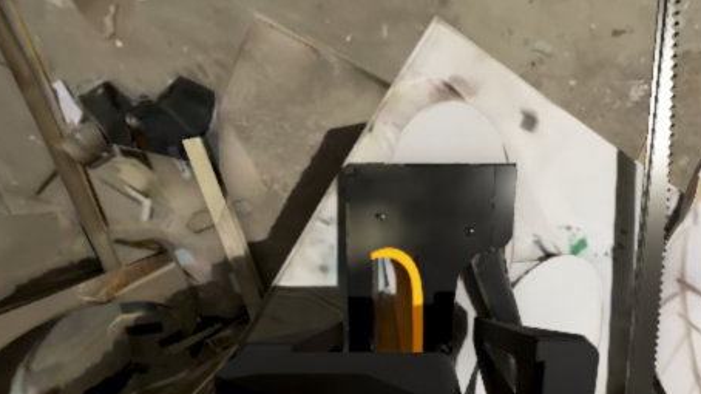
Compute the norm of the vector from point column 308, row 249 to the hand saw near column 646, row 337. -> 8.0 inches
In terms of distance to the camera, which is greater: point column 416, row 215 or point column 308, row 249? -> point column 308, row 249
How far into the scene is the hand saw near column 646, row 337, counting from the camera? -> 6.3 inches
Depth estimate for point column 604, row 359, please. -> 7.0 inches
